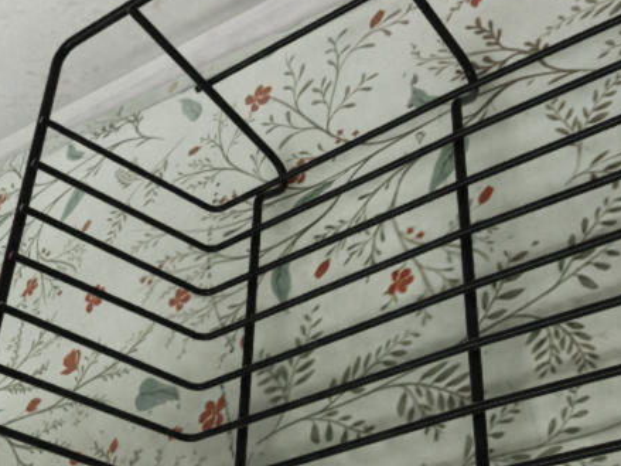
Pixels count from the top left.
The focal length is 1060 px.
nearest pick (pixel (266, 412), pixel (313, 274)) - pixel (266, 412)
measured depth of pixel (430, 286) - 0.444 metres
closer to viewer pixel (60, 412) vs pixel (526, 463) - pixel (526, 463)
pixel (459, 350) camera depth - 0.381 metres
